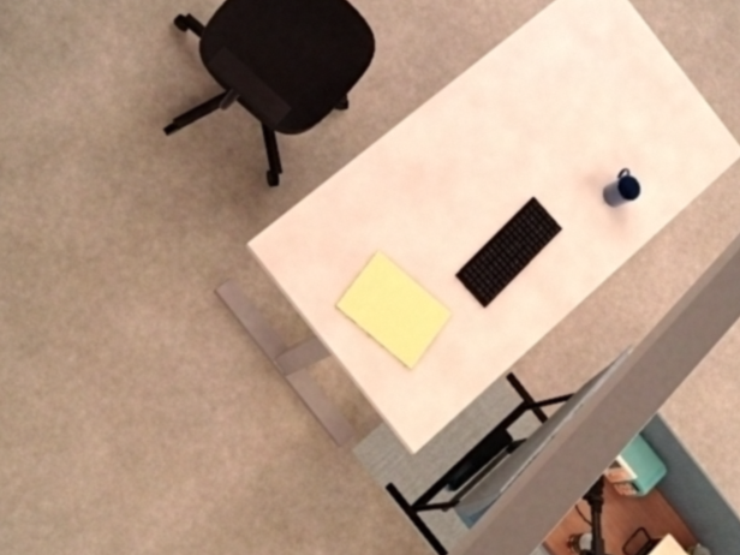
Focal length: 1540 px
From the viewpoint of this photo, the point at (621, 168) is 4.69 metres away.
The distance between the lens and the mug located at (630, 190) is 4.64 metres.
The distance from the computer keyboard located at (511, 250) to the point at (584, 3) is 0.86 metres.
Relative to the camera, the point at (210, 142) sits at a depth of 5.03 metres.
The computer keyboard located at (511, 250) appears at a camera distance of 4.50 metres.
The z-distance from the camera to the point at (584, 3) is 4.76 metres.
